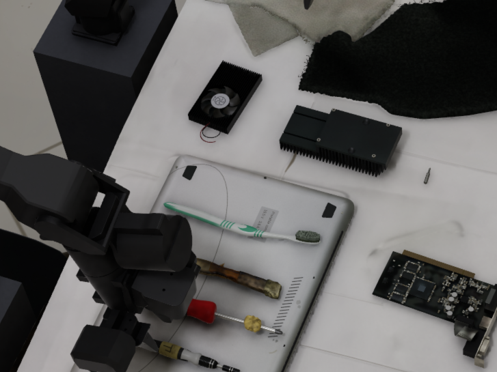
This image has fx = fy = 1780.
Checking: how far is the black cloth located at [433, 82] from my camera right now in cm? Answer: roughly 220 centimetres
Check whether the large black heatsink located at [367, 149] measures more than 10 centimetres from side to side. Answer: no
